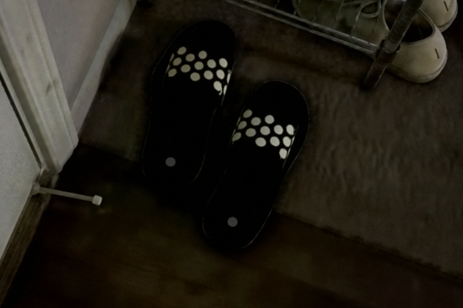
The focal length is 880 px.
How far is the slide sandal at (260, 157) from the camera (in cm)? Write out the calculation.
Actual span ≈ 28.8 cm
Edge pixels: (224, 248), (290, 84)
Span in pixels = √((290 − 224)² + (248 − 84)²) = 177 px
Depth = focal length × actual span ÷ span in pixels = 880 × 28.8 ÷ 177 = 143.2 cm
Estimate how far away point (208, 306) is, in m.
1.305
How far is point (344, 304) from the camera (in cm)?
132.9
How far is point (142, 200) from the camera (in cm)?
134.5
